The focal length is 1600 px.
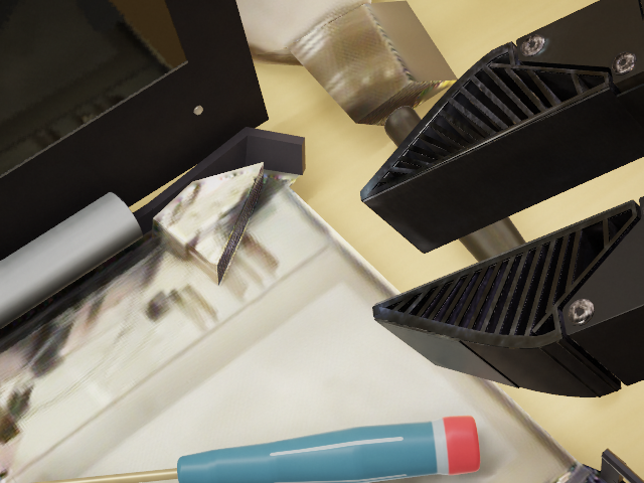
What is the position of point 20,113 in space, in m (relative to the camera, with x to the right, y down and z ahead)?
(-0.082, -0.035, 0.436)

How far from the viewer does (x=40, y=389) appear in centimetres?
45.9

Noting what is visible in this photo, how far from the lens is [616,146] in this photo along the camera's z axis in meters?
0.348

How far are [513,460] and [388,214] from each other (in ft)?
0.345

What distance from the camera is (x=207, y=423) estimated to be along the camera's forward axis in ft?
1.474

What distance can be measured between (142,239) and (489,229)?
0.105 meters

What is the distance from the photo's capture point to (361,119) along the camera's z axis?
1.631 feet

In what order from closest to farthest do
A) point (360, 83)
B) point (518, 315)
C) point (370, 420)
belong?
point (518, 315)
point (370, 420)
point (360, 83)

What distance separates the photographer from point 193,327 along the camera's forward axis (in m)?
0.467

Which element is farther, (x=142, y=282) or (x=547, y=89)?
(x=142, y=282)

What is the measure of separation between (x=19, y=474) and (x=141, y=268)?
73 millimetres

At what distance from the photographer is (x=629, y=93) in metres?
0.333

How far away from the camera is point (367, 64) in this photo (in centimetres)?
50.9

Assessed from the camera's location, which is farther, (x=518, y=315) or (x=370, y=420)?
(x=370, y=420)

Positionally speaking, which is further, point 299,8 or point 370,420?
point 299,8

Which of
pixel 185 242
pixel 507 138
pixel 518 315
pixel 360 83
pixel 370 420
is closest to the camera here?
pixel 518 315

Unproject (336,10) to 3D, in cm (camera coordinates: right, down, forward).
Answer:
(0.5, -7.6, 52.5)

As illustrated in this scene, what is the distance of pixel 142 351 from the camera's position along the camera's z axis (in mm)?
464

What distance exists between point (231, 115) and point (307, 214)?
4.0 cm

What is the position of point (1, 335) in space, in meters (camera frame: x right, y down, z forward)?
(-0.094, 0.028, 0.469)

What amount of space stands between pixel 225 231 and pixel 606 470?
0.132m

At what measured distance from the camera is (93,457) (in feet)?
1.463
